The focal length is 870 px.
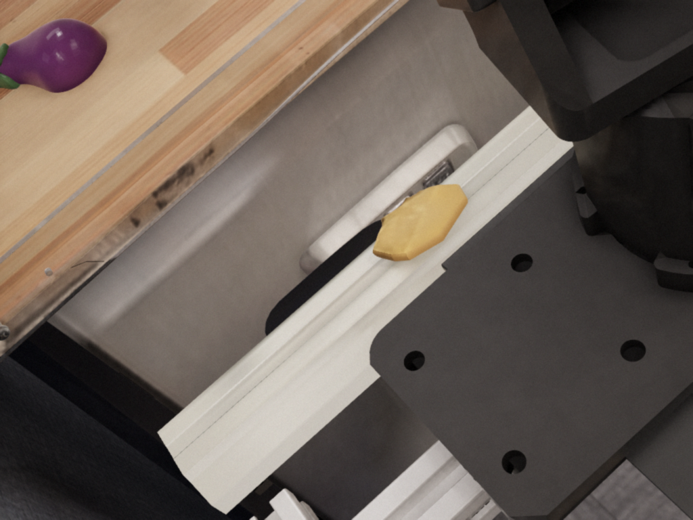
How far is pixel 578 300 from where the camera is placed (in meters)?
0.225

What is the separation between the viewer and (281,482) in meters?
0.583

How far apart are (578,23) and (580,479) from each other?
0.102 meters

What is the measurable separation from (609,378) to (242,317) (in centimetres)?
28.9

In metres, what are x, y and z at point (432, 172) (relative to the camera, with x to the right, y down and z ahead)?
(0.047, -0.048, 0.474)

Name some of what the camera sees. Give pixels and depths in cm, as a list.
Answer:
- purple eggplant (72, 49): 42.8 cm

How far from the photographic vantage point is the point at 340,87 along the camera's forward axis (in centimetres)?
42.1

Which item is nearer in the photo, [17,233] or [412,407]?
[412,407]

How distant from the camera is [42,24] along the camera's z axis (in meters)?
0.481

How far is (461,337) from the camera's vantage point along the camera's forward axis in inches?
9.14

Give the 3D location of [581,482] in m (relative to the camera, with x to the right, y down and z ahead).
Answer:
(0.054, 0.051, 0.200)

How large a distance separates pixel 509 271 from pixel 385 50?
21.6 cm

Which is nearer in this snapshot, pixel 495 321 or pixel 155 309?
pixel 495 321

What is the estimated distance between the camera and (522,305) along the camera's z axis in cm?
23.0

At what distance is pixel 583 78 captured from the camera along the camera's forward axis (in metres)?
0.168

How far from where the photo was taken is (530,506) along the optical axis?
0.201m

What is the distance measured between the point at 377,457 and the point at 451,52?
31.5 centimetres
